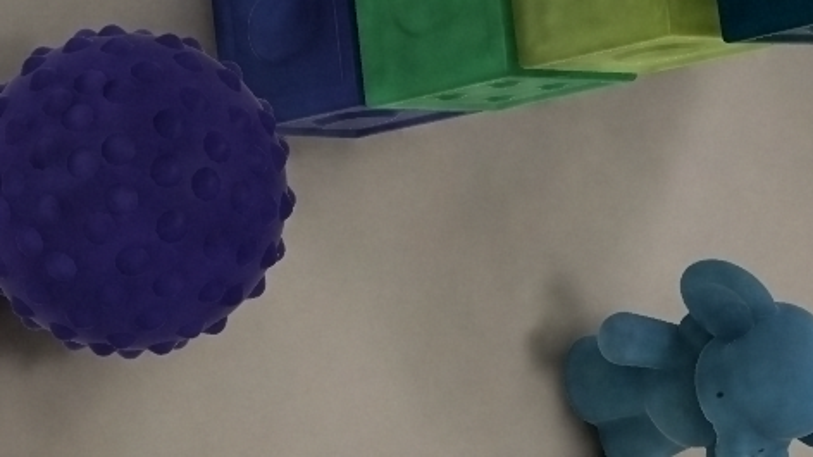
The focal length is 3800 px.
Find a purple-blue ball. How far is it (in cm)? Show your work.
Pixel: (143, 164)
Opposite edges: (148, 29), (148, 350)
Apparent size = 350 - 29 = 321 px
Real size ~ 8.1 cm
Depth = focal length * real size / apparent size = 3800 * 8.1 / 321 = 95.9 cm
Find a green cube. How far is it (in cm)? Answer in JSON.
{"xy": [459, 43], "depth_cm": 101.3}
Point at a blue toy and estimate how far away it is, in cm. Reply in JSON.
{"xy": [691, 385], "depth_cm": 113.6}
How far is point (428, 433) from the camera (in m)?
1.11
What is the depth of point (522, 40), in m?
1.00
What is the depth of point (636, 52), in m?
1.00
